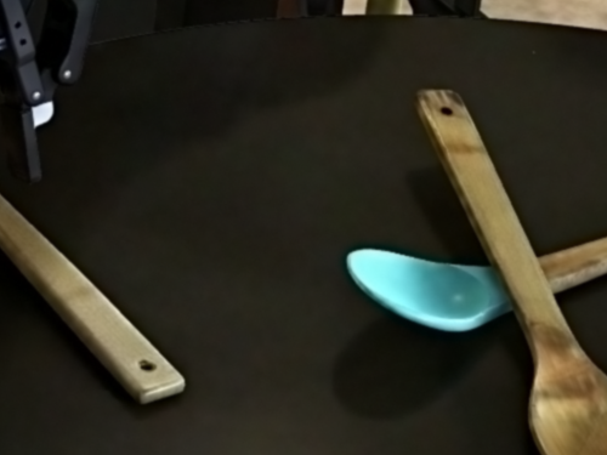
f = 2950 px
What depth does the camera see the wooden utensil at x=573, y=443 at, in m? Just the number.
1.34
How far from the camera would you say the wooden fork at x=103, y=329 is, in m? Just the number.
1.36
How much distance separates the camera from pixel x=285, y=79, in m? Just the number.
1.55
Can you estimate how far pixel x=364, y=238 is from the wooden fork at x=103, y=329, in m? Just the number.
0.16
